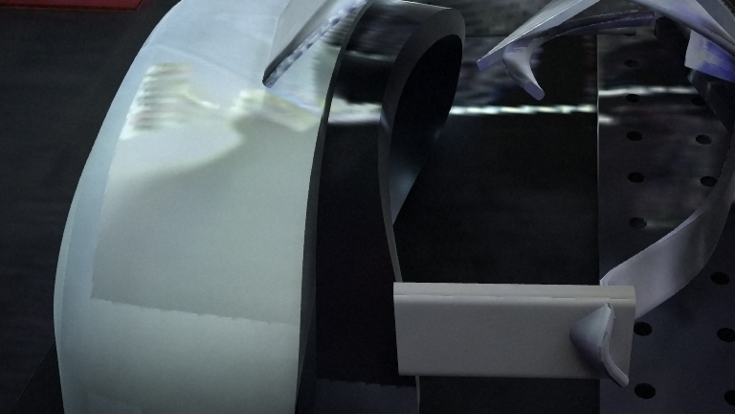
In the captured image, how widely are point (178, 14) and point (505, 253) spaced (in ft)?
0.44

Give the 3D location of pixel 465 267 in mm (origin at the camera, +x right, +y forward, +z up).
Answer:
(33, 390, -20)

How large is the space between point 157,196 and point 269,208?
29mm

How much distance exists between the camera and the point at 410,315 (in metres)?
0.27

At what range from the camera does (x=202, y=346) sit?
288 millimetres

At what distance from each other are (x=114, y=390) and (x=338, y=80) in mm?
109

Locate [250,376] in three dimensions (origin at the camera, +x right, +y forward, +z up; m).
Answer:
(-0.029, 0.290, -0.042)

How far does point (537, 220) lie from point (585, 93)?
0.09m

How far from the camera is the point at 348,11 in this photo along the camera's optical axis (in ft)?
1.00

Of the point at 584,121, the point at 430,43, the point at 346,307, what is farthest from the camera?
the point at 584,121

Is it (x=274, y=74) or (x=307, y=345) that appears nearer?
(x=274, y=74)

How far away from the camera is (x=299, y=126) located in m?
0.32

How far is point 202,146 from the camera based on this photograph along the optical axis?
310mm

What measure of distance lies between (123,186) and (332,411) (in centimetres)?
7.8

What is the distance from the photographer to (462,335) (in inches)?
10.56

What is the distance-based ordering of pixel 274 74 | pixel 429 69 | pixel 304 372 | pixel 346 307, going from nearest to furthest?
pixel 346 307
pixel 274 74
pixel 304 372
pixel 429 69

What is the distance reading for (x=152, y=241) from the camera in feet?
0.95

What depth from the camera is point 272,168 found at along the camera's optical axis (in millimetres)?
310

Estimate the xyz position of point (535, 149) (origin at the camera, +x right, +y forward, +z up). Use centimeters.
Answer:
(6.4, 44.4, 2.2)

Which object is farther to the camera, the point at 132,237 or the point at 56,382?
the point at 56,382

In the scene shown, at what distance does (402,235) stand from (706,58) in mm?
117

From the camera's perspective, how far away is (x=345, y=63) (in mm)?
347

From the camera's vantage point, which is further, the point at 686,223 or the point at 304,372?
the point at 304,372
